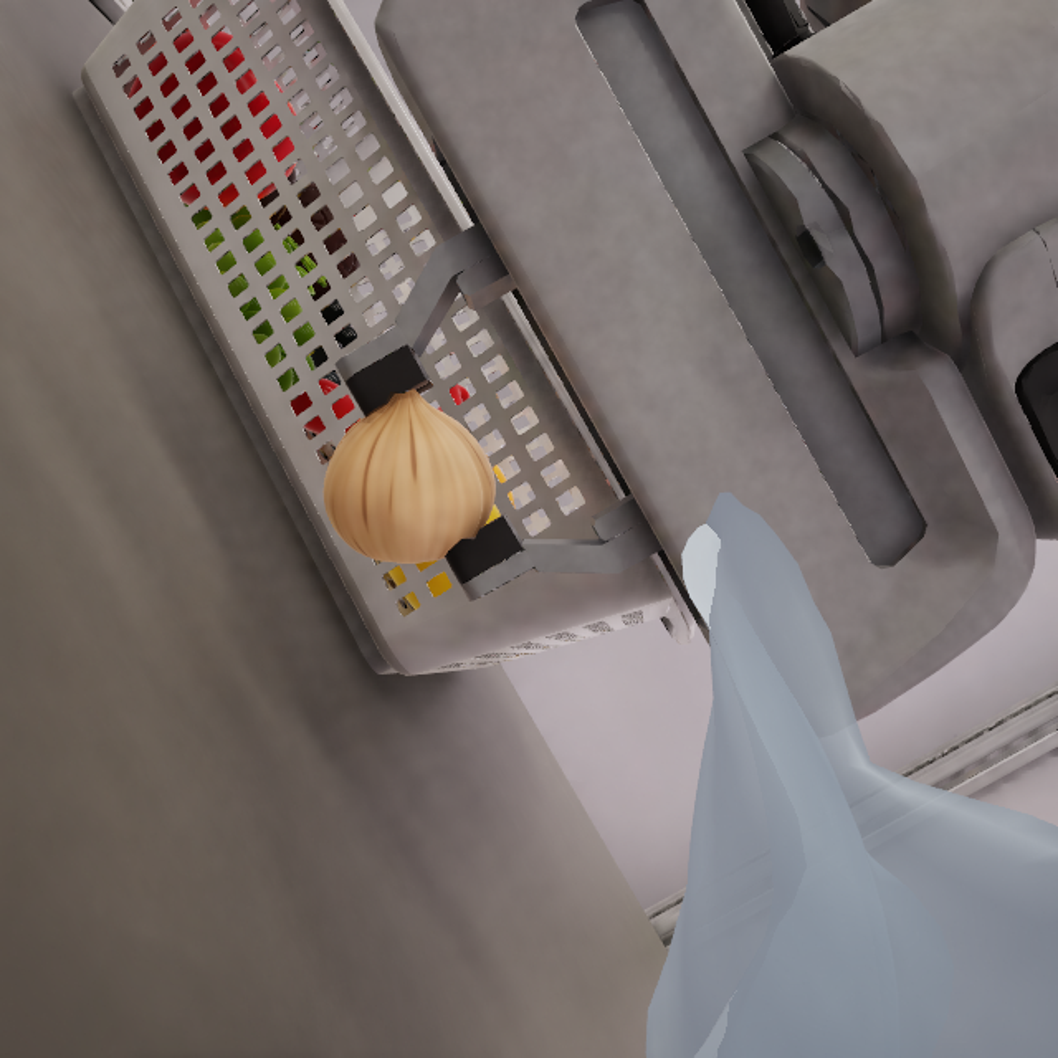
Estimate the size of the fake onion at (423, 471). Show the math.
Physical size: about 3.9 cm
Opposite edges: (349, 546), (465, 430)
Size in the image = sqrt((465 - 349)^2 + (546 - 430)^2) = 164 px
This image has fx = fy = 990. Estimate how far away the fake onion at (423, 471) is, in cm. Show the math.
Depth = focal length * physical size / size in the image = 990 * 3.9 / 164 = 23.5 cm
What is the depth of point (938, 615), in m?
0.221
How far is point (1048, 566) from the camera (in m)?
0.721
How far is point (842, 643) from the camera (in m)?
0.225
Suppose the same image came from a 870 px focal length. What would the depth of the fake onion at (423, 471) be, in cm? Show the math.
Depth = focal length * physical size / size in the image = 870 * 3.9 / 164 = 20.7 cm
